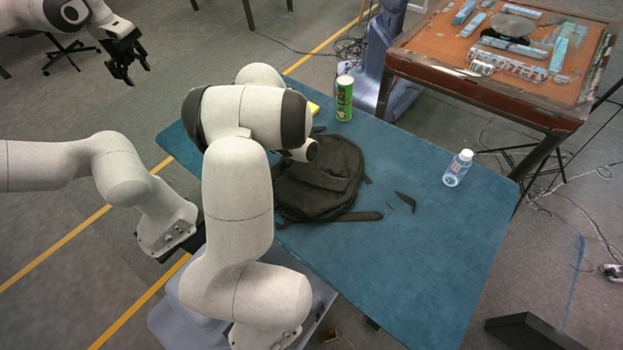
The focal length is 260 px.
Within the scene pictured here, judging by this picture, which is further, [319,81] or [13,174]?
[319,81]

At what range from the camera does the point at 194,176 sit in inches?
80.62

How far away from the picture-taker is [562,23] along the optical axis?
1.53 m

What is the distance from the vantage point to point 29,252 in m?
1.79

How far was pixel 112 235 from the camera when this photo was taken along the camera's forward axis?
1813mm

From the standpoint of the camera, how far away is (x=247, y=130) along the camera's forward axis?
1.324 feet

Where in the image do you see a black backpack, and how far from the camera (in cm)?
[322, 184], 96.4 cm

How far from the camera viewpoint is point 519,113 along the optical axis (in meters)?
1.26

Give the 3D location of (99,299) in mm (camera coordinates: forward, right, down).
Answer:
(1584, -1285, 754)

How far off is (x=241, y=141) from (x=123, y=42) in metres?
0.70

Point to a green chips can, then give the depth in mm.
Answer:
(345, 89), 1058 mm

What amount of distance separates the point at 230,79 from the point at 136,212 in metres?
1.56

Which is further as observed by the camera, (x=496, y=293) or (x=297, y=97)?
(x=496, y=293)

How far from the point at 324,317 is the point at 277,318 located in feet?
3.79

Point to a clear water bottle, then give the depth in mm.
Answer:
(457, 170), 899 mm

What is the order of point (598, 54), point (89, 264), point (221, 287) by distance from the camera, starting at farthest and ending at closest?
point (89, 264), point (598, 54), point (221, 287)

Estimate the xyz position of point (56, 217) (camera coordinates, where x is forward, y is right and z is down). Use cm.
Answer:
(192.6, -187.9, 31.0)

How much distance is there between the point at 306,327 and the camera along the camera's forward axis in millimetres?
986

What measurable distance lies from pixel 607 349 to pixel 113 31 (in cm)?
245.5

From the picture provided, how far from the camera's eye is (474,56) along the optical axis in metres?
1.38

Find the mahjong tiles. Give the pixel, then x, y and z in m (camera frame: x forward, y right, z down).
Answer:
(476, 55), at (1.374, 0.867, -0.631)
